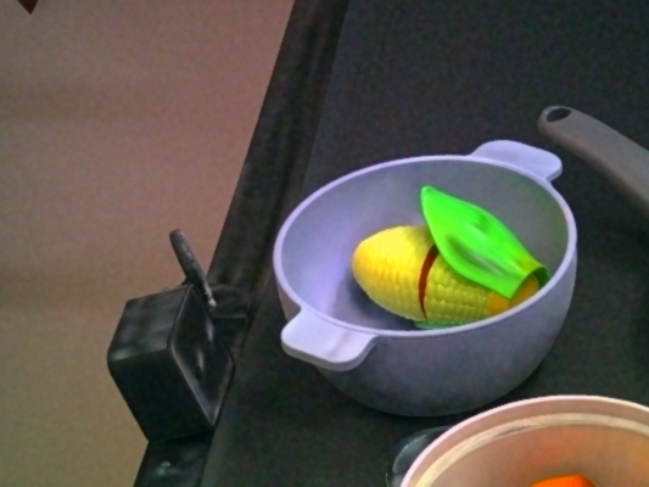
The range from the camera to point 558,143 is 4.3 feet.
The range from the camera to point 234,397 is 4.1 feet.
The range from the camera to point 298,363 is 4.2 feet.
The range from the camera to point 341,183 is 4.2 feet.
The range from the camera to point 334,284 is 4.2 feet.
